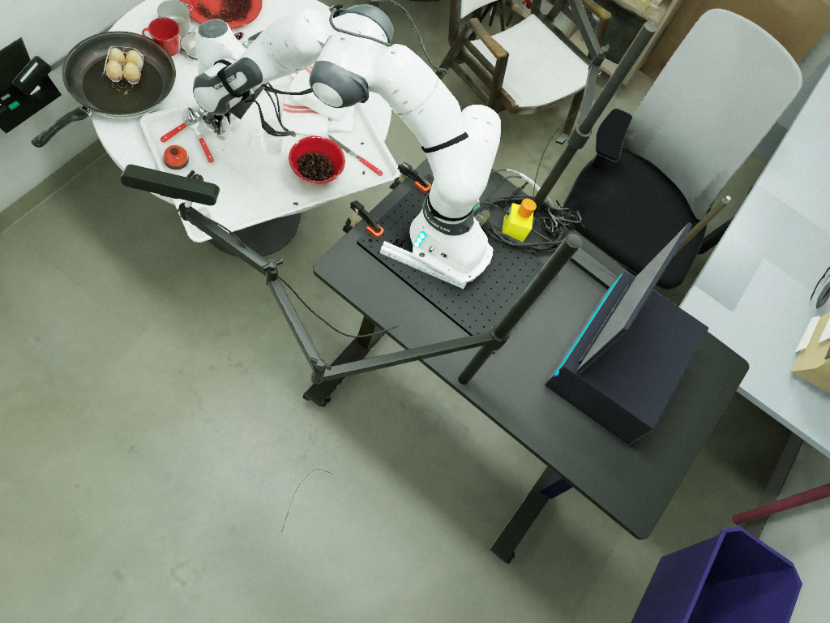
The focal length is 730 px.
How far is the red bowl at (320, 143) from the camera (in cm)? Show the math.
True size ~ 16.3 cm
Opposite edges: (288, 159), (345, 159)
Size in pixels = 345 - 288 = 57 px
Depth = focal length * true size / size in pixels = 730 * 16.3 / 57 = 208.8 cm
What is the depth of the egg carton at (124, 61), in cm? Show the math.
True size ~ 10.0 cm
Opposite edges: (121, 80), (128, 47)
Size in pixels = sqrt((128 - 121)**2 + (80 - 47)**2) = 34 px
Depth = focal length * true size / size in pixels = 730 * 10.0 / 34 = 214.7 cm
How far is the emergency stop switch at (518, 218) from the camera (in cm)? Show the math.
True size ~ 11.2 cm
Opposite edges: (511, 236), (528, 198)
Size in pixels = sqrt((528 - 511)**2 + (236 - 198)**2) = 42 px
Depth = focal length * true size / size in pixels = 730 * 11.2 / 42 = 194.7 cm
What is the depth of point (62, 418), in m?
2.45
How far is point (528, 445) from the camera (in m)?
1.75
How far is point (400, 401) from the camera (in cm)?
269.3
